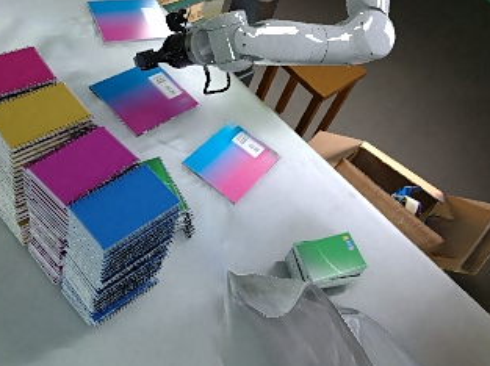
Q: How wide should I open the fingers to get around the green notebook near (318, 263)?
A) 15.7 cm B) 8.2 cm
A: B
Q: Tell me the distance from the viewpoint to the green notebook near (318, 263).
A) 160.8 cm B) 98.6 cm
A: B
